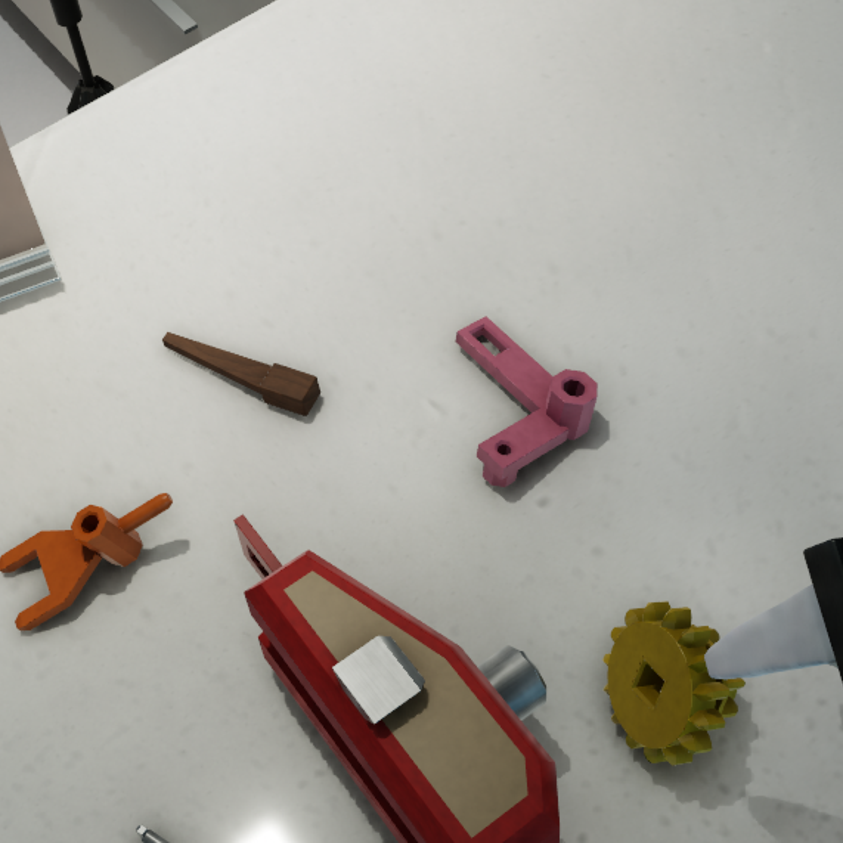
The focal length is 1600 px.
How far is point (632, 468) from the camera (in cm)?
76.8
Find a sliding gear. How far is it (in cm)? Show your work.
Location: (651, 640)
Endpoints: (628, 611), (706, 751)
Size in the image = sqrt((706 - 628)**2 + (751 - 611)**2) = 160 px
Actual size ~ 6.5 cm
Distance from the camera = focal length * actual size / size in the image = 1600 * 6.5 / 160 = 65.0 cm
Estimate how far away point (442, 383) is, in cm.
80.4
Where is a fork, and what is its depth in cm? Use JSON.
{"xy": [95, 526], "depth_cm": 73.4}
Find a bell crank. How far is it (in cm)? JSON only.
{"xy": [560, 394], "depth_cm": 76.0}
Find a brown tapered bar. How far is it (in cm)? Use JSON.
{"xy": [294, 393], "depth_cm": 78.5}
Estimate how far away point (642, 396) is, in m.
0.794
